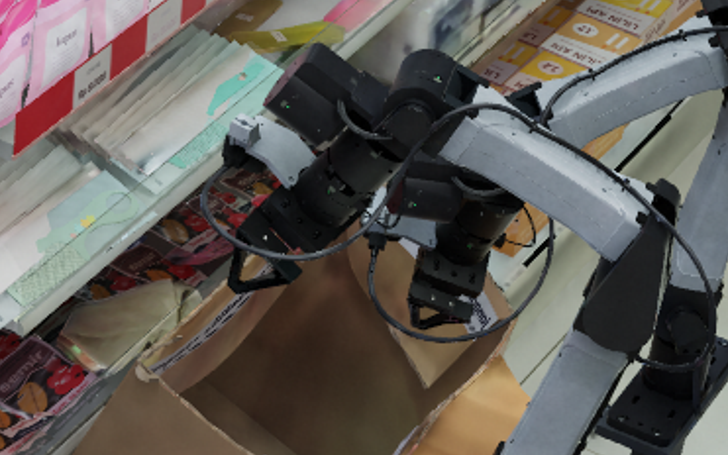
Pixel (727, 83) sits 3.26 meters from the camera.
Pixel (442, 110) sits 2.89 meters from the camera.
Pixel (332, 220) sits 2.99 meters from the camera.
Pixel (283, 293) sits 3.67 meters from the camera.
